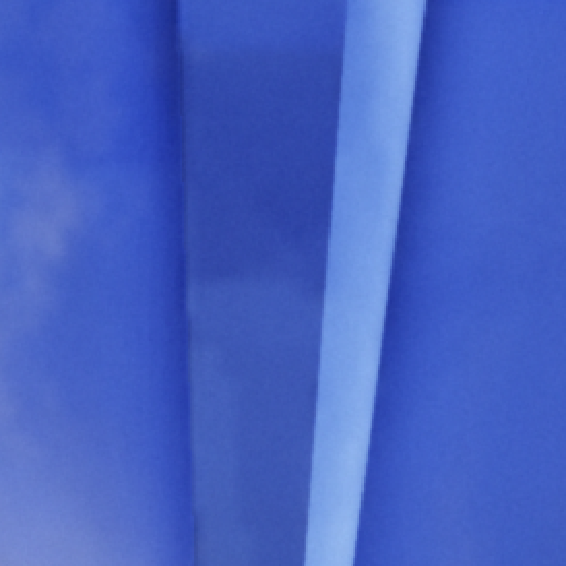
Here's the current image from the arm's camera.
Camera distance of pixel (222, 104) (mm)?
roughly 25 mm
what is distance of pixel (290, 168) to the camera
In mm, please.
roughly 25 mm
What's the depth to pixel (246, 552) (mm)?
roughly 34 mm
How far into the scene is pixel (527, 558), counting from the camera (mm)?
roughly 44 mm
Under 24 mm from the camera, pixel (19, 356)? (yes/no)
no
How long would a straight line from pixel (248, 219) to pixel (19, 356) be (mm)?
roughly 19 mm
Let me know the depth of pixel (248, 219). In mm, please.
roughly 27 mm
